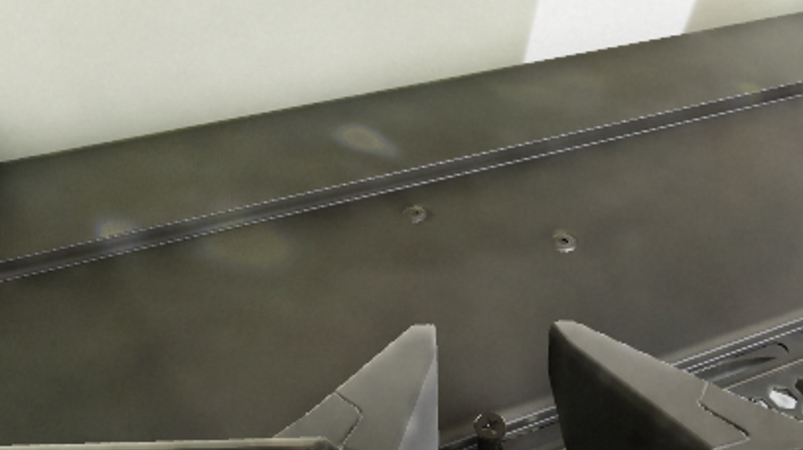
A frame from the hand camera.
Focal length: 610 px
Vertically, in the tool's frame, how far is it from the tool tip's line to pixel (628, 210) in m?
0.008 up
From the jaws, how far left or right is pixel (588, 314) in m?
0.028 right
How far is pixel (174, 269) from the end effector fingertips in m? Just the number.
0.094
